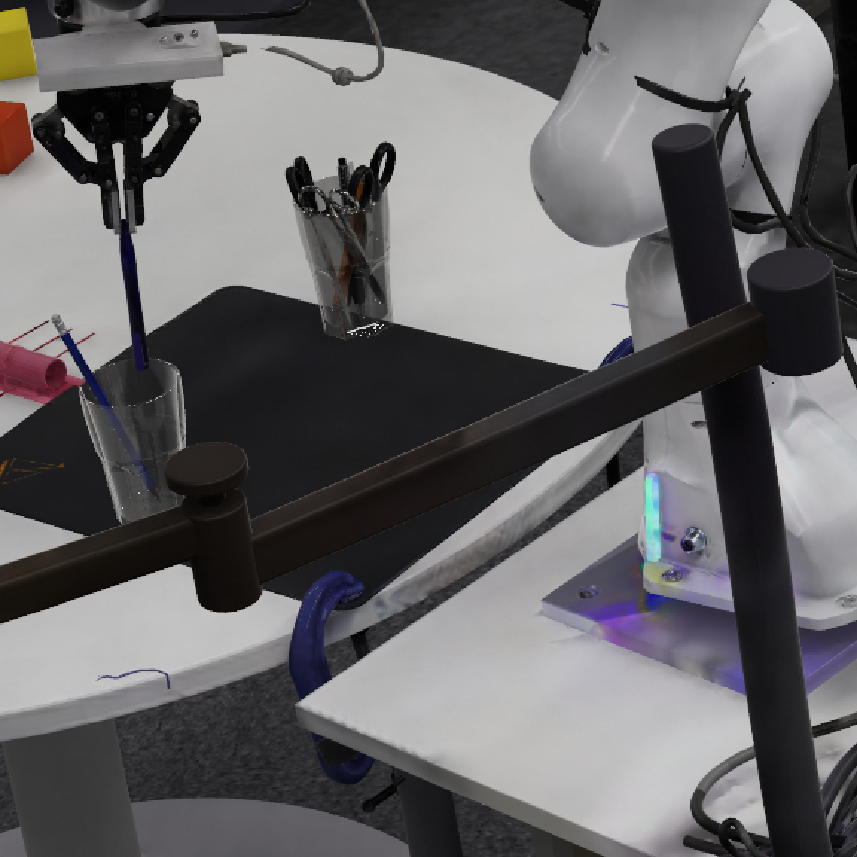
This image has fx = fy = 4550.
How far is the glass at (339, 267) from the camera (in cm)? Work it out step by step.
Real span: about 6.4 cm
Endpoints: (311, 271), (389, 261)
Span in the image = sqrt((389 - 311)^2 + (271 - 261)^2) = 79 px
Depth = focal length * real span / span in the image = 4550 * 6.4 / 79 = 368.6 cm
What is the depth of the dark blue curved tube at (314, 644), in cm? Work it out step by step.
Real span: about 9.7 cm
Endpoints: (296, 693), (342, 571)
Span in the image = sqrt((342 - 296)^2 + (693 - 571)^2) = 130 px
Depth = focal length * real span / span in the image = 4550 * 9.7 / 130 = 339.5 cm
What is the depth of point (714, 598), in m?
3.177
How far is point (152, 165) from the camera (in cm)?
334.0
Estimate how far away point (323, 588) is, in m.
3.333
